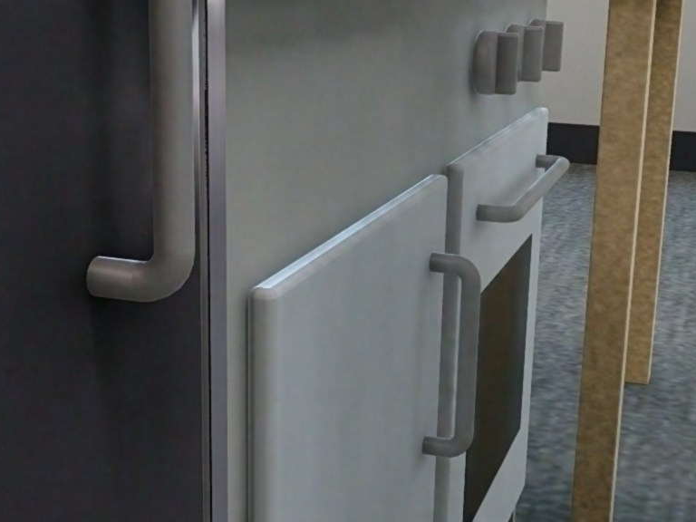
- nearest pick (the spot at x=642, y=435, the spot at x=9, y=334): the spot at x=9, y=334
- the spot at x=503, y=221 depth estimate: 680 millimetres
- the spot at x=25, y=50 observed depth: 254 millimetres
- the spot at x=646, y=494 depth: 1128 millimetres
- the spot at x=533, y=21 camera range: 839 millimetres
